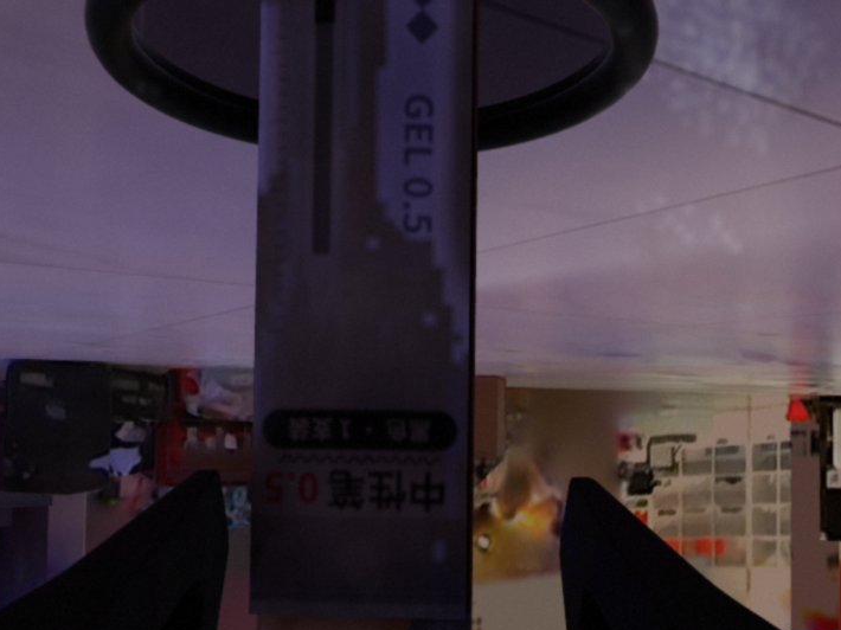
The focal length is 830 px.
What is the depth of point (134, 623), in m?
0.081
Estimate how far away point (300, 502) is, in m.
0.120
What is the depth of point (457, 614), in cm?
11.9
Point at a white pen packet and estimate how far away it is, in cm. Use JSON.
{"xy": [396, 477], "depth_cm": 11.9}
